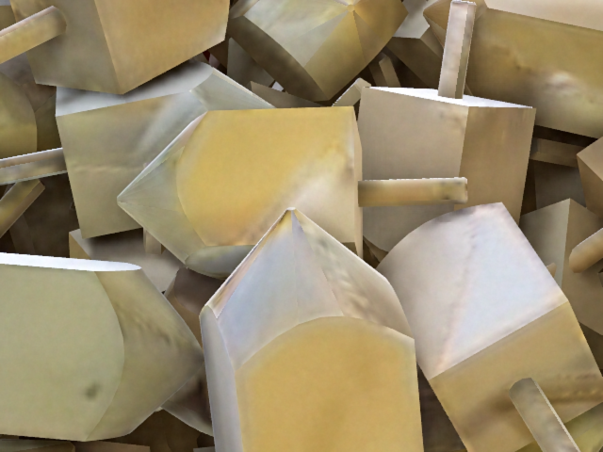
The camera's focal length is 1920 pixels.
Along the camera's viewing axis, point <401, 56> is 51 cm out.
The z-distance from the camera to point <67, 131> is 43 cm.
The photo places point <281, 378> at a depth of 38 cm.
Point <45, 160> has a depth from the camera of 45 cm.
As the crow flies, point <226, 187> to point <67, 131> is 5 cm.
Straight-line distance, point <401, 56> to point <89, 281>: 14 cm.
